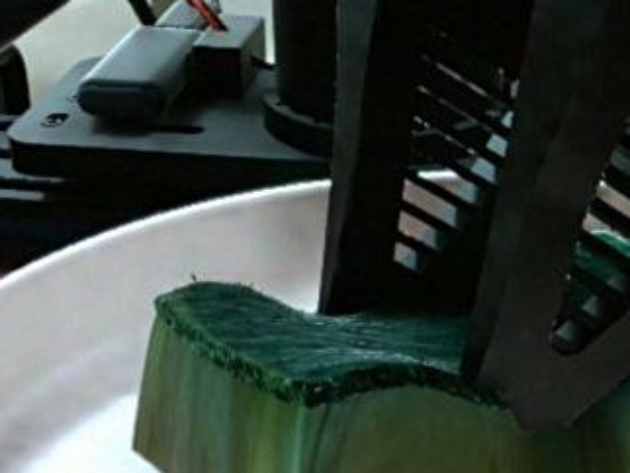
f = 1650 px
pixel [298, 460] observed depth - 211 millimeters.
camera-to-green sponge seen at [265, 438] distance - 217 millimeters.
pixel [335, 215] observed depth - 260 millimeters.
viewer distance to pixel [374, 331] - 244 millimeters.
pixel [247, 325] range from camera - 236 millimeters.
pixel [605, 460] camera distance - 237 millimeters.
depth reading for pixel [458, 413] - 221 millimeters.
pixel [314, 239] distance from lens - 320 millimeters.
